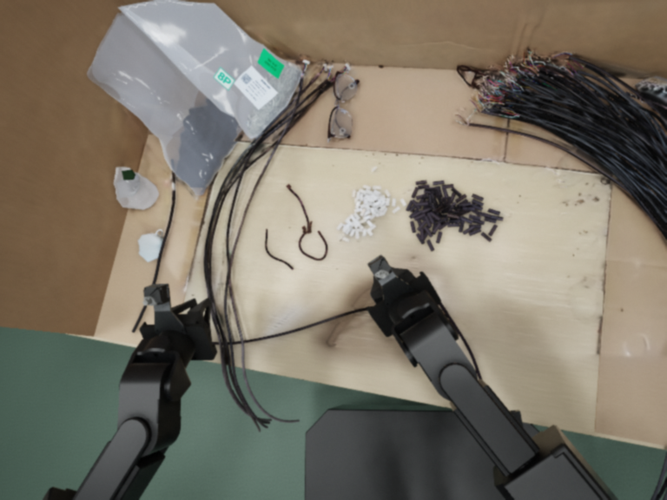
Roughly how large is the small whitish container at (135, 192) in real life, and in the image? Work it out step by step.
True size ≈ 7.1 cm
Opposite edges: (133, 208), (138, 172)
Size in pixels = √((138 − 133)² + (208 − 172)²) = 36 px
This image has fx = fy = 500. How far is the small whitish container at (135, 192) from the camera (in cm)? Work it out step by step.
Depth = focal length × true size ÷ size in pixels = 500 × 7.1 ÷ 36 = 98.6 cm
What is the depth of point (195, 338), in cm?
72.2
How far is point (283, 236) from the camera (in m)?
0.941
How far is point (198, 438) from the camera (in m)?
1.635
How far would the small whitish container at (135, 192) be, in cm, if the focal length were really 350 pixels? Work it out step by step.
Depth = focal length × true size ÷ size in pixels = 350 × 7.1 ÷ 36 = 69.0 cm
